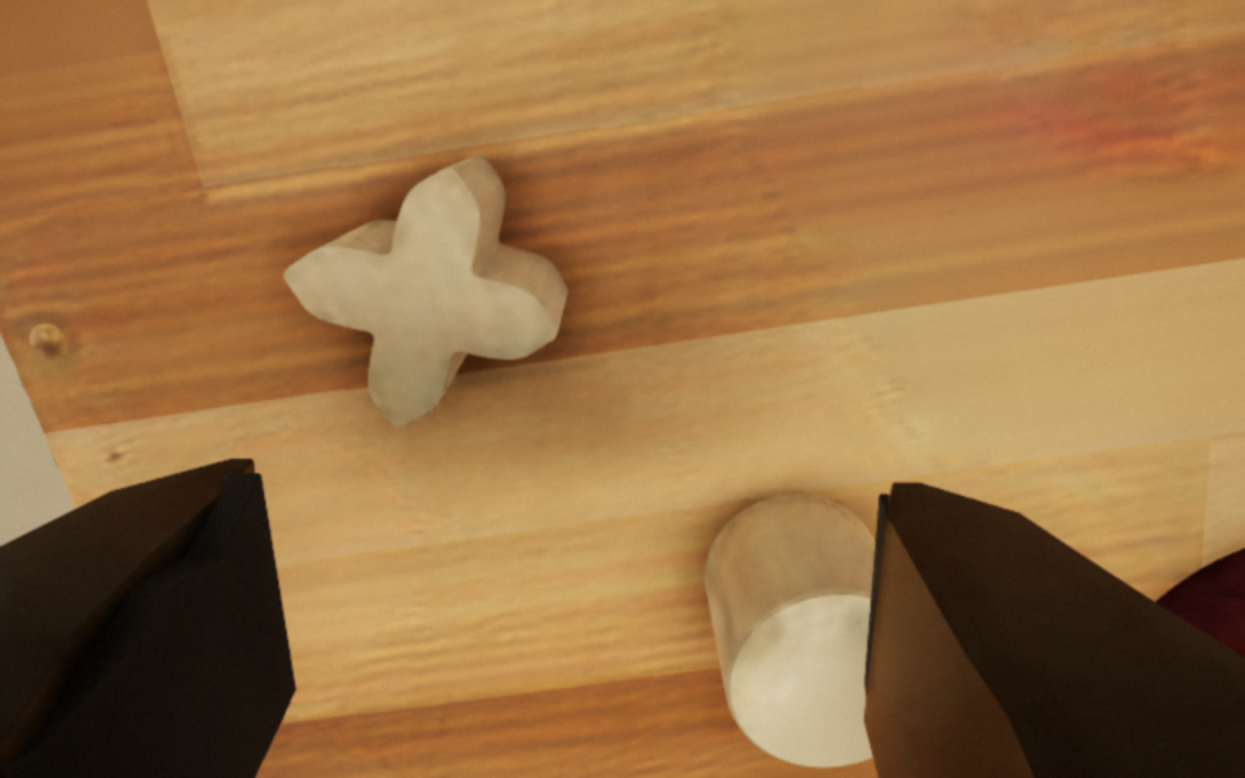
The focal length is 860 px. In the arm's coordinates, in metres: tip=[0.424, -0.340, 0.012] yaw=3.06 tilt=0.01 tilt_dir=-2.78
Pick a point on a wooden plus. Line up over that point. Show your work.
Wooden plus: at (466, 289)
Going straight down, the gripper lands at: (592, 374)
Offset right in the image ≈ -0.014 m
Offset up in the image ≈ 0.019 m
Image right, in the arm's axes = (cos(yaw), sin(yaw)) = (cos(3.06), sin(3.06)) = (-0.997, 0.082)
Image up, in the arm's axes = (-sin(yaw), cos(yaw)) = (-0.082, -0.997)
Move = offset right · image right + offset up · image up = -0.014 · (-0.997, 0.082) + 0.019 · (-0.082, -0.997) = (0.012, -0.020) m
Target = tip + move = (0.424, -0.340) + (0.012, -0.020) = (0.436, -0.360) m
Length of the move = √(0.012² + (-0.020)²) = 0.023 m
Lined up to begin with (within 0.02 m)? 0.023 ≥ 0.02, so no
